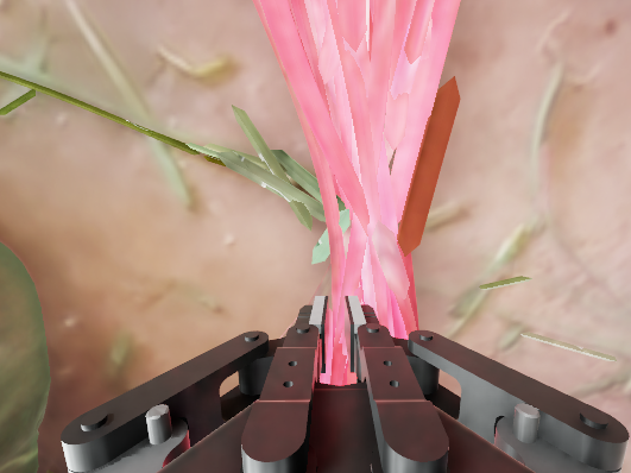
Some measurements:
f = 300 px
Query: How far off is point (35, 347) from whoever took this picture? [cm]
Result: That's 20.4 cm.
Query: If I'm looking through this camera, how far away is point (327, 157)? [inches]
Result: It's 6.2 in away.
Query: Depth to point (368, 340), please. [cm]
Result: 10.2 cm.
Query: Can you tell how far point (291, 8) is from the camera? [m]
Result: Approximately 0.160 m.
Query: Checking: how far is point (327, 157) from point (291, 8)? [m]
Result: 0.077 m or so.
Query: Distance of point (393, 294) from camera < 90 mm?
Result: no
